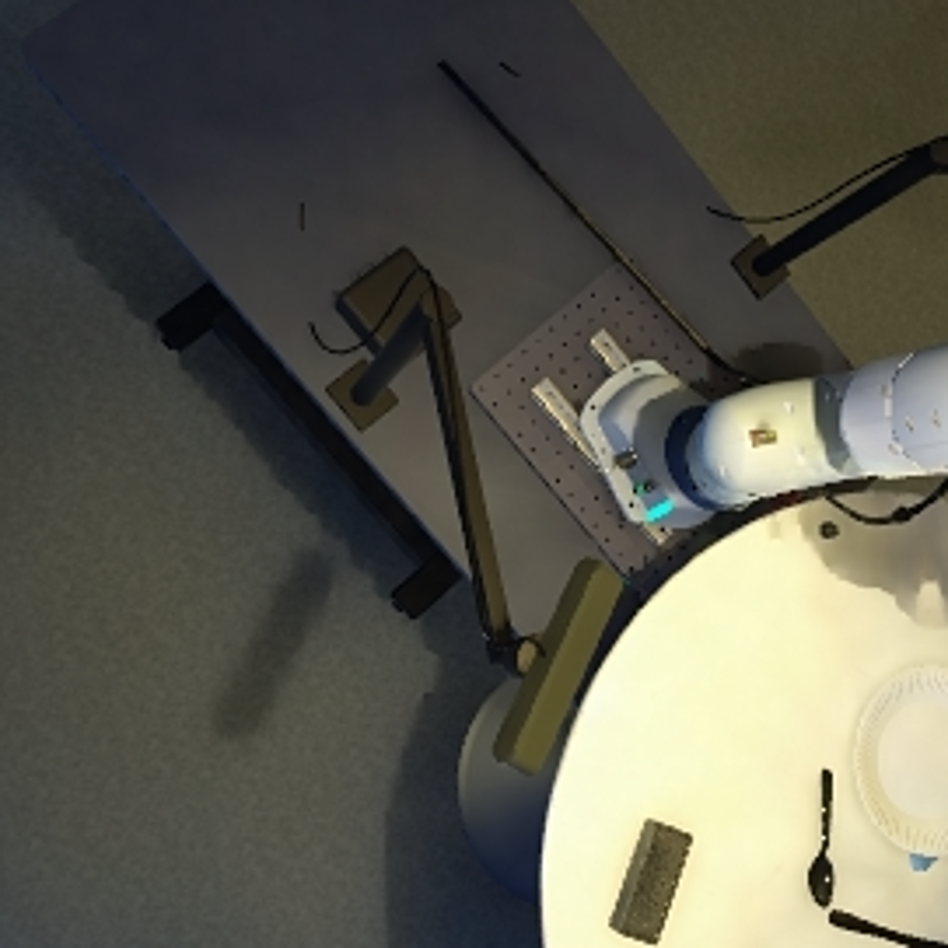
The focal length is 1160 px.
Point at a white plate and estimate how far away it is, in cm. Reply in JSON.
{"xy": [946, 778], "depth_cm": 140.6}
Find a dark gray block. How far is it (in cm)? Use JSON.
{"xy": [645, 921], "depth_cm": 124.6}
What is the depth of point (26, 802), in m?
2.105
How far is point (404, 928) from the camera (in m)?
2.284
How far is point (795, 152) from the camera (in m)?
2.704
